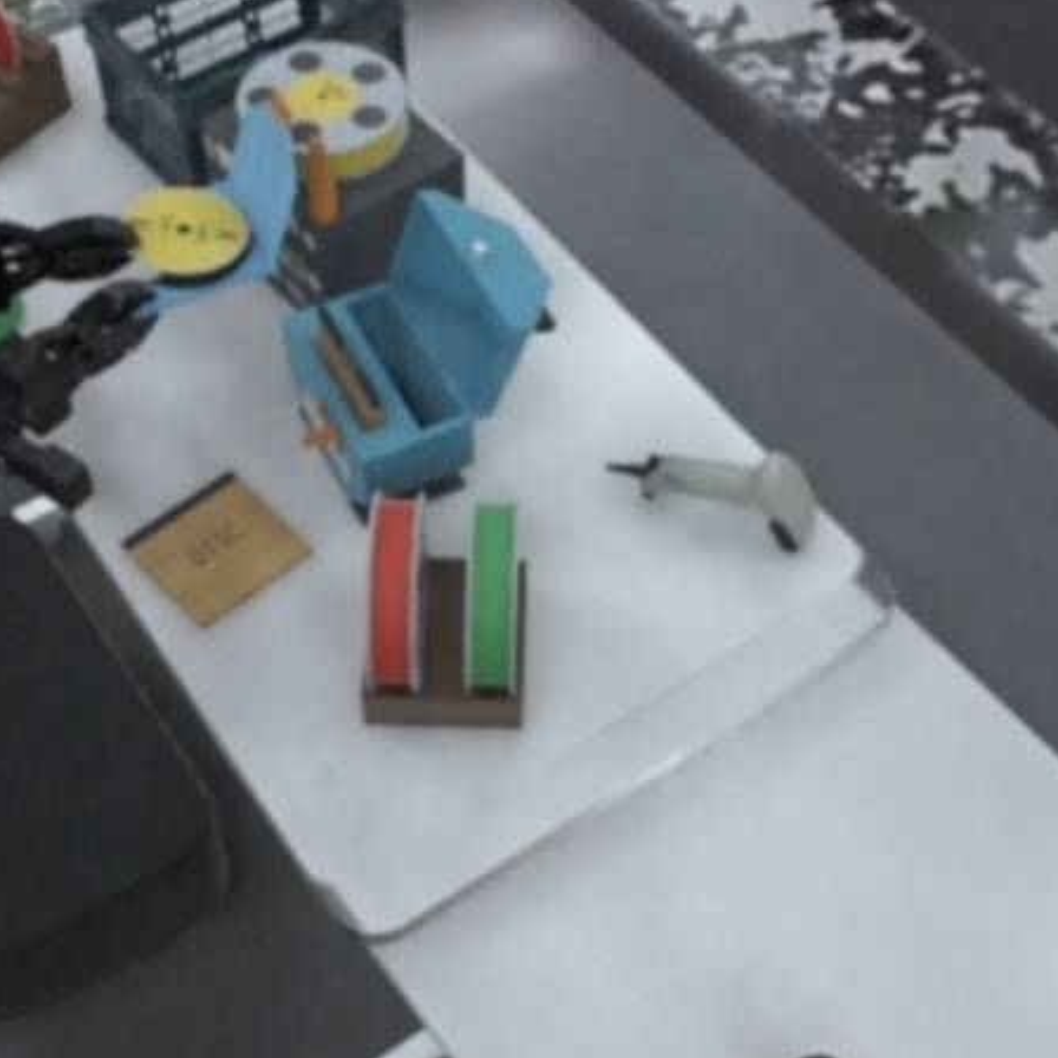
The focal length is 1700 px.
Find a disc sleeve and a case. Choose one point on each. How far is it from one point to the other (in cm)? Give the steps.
Disc sleeve: pixel (180, 549), depth ≈ 159.1 cm
Case: pixel (475, 301), depth ≈ 164.7 cm
Gap across the image ≈ 36.4 cm
Depth gap = 164.7 - 159.1 = 5.6 cm
Straight-line distance = √(gap across the image² + depth gap²) = √(36.4² + 5.6²) = 36.8 cm
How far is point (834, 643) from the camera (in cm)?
154.6
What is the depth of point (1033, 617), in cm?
247.1
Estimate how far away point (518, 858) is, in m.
1.42
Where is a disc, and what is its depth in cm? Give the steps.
Position in the image: (197, 206)
Edge pixels: (137, 231), (247, 231)
Span in pixels = 247 - 137 = 110 px
Real span ≈ 10.2 cm
Depth = focal length × real span / span in pixels = 1700 × 10.2 / 110 = 157.6 cm
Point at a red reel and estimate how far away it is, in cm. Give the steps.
Position in the image: (390, 593)
Edge pixels: (392, 682), (399, 501)
Span in pixels = √((399 - 392)² + (682 - 501)²) = 181 px
Real span ≈ 15.2 cm
Depth = focal length × real span / span in pixels = 1700 × 15.2 / 181 = 142.8 cm
